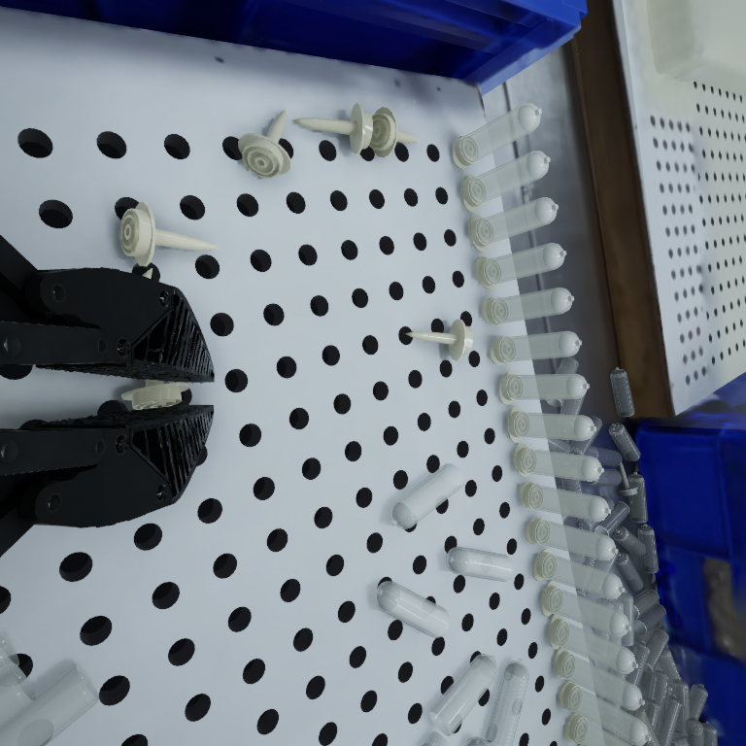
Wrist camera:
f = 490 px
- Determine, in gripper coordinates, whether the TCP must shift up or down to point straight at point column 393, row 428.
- Down
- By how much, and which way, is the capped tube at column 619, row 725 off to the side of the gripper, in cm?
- Right: 20.5 centimeters
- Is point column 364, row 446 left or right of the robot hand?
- Right
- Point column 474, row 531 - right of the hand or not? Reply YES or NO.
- YES
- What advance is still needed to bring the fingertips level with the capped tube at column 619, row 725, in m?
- 0.140 meters
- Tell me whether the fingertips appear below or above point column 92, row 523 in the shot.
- Above
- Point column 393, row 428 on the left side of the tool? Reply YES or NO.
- NO
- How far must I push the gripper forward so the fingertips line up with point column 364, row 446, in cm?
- 6.0 centimeters
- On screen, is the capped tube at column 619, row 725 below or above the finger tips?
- Below
